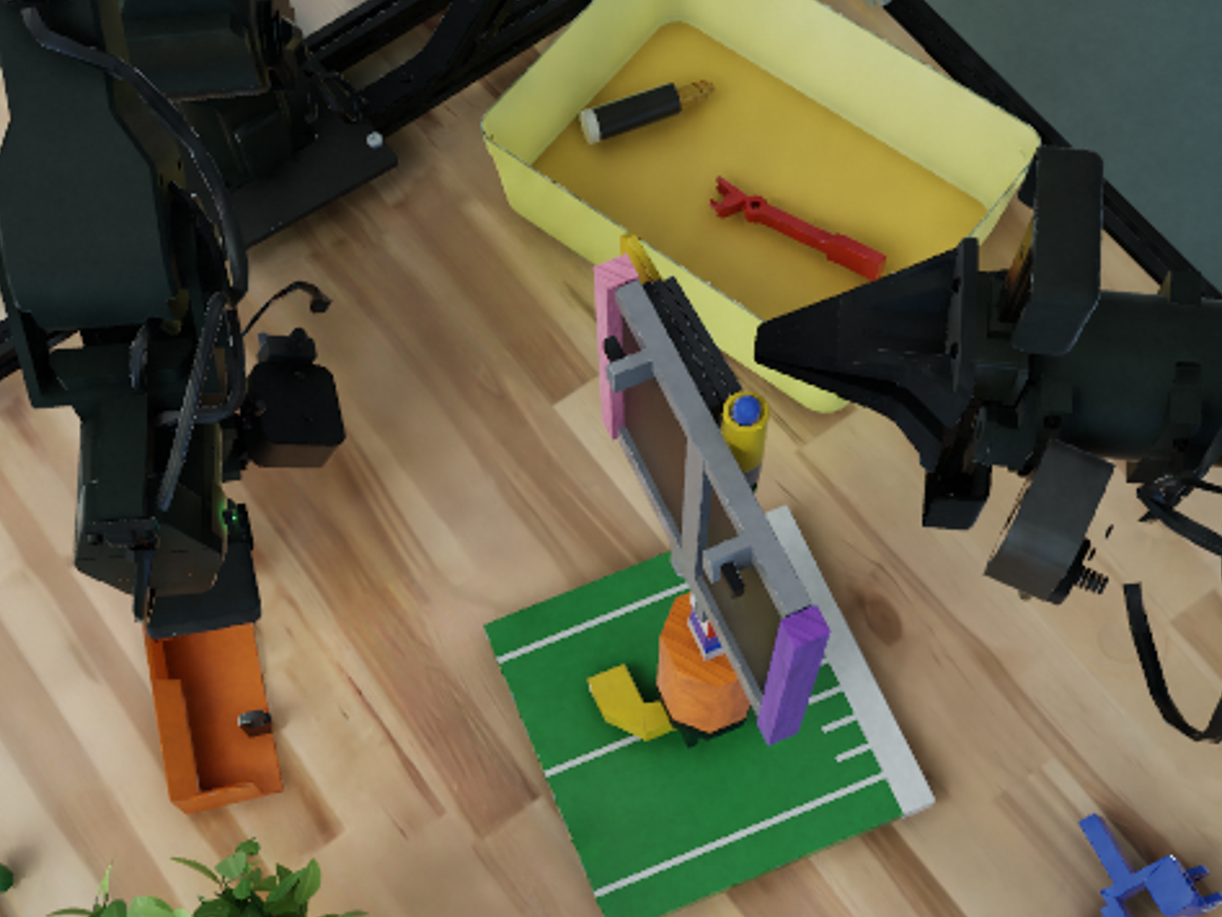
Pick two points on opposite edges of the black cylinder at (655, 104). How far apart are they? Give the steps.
Real size ≈ 8.1 cm
Edge pixels: (582, 129), (714, 85)
Size in the image = sqrt((714 - 582)^2 + (129 - 85)^2) = 139 px
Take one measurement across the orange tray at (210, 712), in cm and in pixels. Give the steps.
Real size ≈ 5.8 cm
Edge pixels: (157, 721), (268, 703)
Size in the image = sqrt((268 - 157)^2 + (721 - 703)^2) = 112 px
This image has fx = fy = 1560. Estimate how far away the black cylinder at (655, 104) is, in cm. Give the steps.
Depth = focal length * real size / size in the image = 1560 * 8.1 / 139 = 90.9 cm
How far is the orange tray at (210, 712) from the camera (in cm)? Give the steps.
Depth = focal length * real size / size in the image = 1560 * 5.8 / 112 = 80.8 cm
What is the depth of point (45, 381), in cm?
61.6
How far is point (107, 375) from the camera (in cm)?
60.5
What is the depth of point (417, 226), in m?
0.902
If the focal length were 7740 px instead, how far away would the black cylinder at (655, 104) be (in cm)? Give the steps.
Depth = focal length * real size / size in the image = 7740 * 8.1 / 139 = 451.0 cm
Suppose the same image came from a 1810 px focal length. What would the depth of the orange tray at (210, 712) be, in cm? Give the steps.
Depth = focal length * real size / size in the image = 1810 * 5.8 / 112 = 93.7 cm
